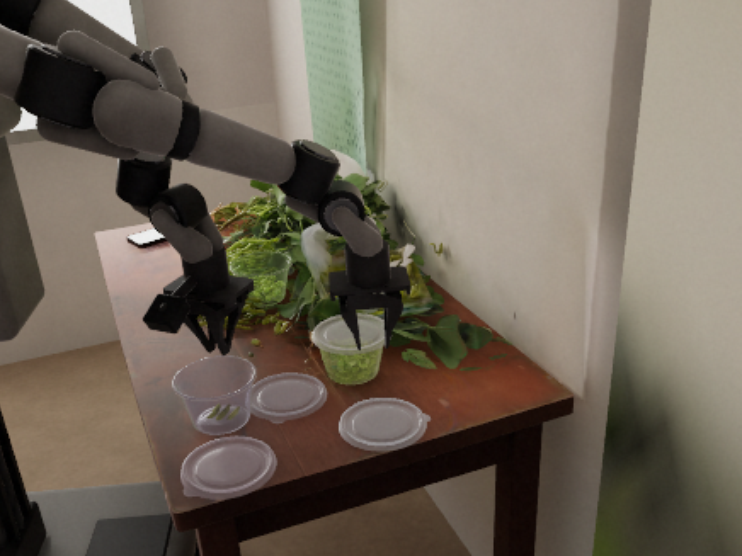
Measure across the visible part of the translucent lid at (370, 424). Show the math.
True size ≈ 12.0 cm
Opposite edges: (338, 424), (426, 424)
Apparent size = 426 − 338 = 88 px
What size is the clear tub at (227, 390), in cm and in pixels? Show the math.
True size ≈ 9.9 cm
Opposite edges: (178, 395), (251, 395)
Apparent size = 251 − 178 = 73 px
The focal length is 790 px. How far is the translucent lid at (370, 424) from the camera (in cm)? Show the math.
Depth = focal length × true size ÷ apparent size = 790 × 12.0 ÷ 88 = 107.7 cm
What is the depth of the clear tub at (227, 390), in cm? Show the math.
Depth = focal length × true size ÷ apparent size = 790 × 9.9 ÷ 73 = 107.1 cm
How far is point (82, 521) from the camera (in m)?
1.546
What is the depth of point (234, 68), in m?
2.419
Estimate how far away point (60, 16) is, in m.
1.149
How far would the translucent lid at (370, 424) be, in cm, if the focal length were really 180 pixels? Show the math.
Depth = focal length × true size ÷ apparent size = 180 × 12.0 ÷ 88 = 24.5 cm
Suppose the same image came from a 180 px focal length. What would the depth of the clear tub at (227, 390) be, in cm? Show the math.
Depth = focal length × true size ÷ apparent size = 180 × 9.9 ÷ 73 = 24.4 cm
